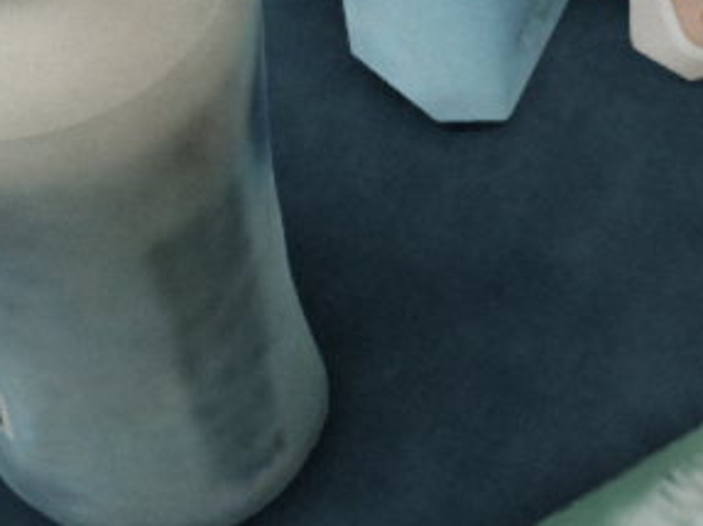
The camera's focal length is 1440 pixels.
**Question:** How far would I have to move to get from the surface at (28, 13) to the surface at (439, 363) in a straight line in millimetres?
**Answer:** 140

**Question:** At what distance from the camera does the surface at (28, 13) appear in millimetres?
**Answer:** 159

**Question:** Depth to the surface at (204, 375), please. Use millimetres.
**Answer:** 223

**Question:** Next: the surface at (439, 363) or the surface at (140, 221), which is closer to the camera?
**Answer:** surface at (140, 221)

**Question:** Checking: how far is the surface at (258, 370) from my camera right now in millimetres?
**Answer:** 235

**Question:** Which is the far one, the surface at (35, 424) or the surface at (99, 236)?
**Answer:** surface at (35, 424)

